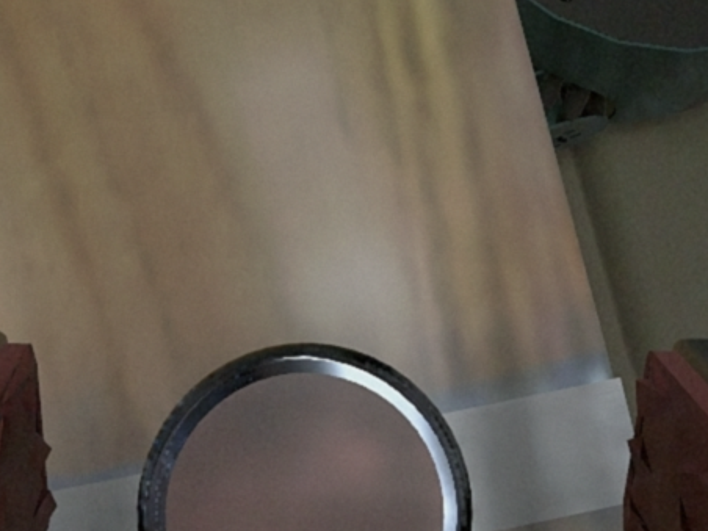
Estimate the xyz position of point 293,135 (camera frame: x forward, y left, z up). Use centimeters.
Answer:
(13.3, 0.9, 1.9)

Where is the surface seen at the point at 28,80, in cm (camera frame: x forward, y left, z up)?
(13.2, 4.7, 2.7)

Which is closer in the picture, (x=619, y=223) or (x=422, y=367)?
(x=422, y=367)

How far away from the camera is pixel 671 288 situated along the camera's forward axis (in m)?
1.047

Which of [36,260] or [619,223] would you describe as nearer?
[36,260]

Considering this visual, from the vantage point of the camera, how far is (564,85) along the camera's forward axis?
99.8 cm

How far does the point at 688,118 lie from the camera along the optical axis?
1076 millimetres

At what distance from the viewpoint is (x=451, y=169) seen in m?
0.133

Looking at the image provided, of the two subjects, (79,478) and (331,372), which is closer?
(331,372)

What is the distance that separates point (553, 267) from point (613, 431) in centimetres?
2.4

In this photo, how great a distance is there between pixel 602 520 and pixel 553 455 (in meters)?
0.011

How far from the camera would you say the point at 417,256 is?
0.429 ft

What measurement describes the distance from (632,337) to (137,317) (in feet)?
3.196

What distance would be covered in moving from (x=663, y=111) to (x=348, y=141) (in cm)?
93.7

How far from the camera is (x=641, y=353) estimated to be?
1035mm

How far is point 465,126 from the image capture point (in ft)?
0.439

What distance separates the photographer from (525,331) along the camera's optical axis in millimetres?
130

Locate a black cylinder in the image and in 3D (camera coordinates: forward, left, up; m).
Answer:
(354, 497), at (0.050, 0.000, -0.013)
